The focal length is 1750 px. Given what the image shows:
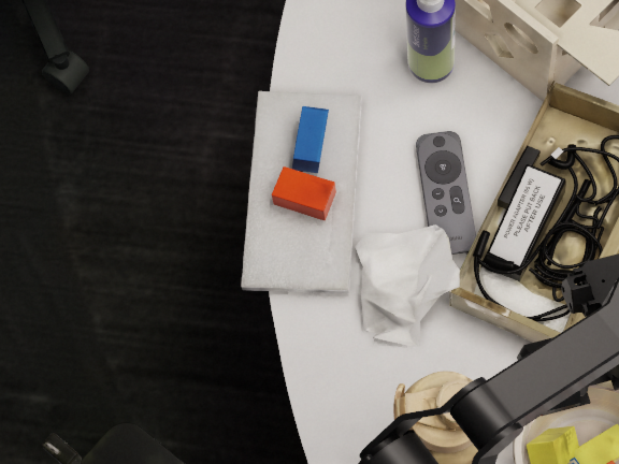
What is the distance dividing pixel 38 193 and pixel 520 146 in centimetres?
108.6

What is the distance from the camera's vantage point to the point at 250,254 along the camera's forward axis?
1844 millimetres

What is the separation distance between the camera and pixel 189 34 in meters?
2.830

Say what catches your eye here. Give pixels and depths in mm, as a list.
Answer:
- spray bottle [427,62]: 1866 mm
- yellow block [549,445]: 1691 mm
- white crumpled tissue [407,286]: 1816 mm
- chair [44,23]: 2742 mm
- power adapter cable [581,162]: 1845 mm

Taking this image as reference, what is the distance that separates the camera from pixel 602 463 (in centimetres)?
172.5

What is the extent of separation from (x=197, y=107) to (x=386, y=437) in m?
1.507

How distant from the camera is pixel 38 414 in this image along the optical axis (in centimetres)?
261.8

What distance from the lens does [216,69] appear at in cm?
280.5

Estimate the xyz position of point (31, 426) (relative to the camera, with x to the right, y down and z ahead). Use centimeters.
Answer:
(-41.5, 29.1, 261.2)

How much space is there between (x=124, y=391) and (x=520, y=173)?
3.218 ft

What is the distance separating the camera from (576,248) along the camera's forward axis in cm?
183.2

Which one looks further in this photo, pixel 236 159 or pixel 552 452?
pixel 236 159

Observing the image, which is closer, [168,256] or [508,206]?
[508,206]

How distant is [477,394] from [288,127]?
656 mm

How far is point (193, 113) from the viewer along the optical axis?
2.779 metres

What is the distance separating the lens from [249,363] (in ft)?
8.610

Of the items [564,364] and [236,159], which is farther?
[236,159]

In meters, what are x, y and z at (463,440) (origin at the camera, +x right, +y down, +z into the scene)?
(0.135, 0.183, 1.530)
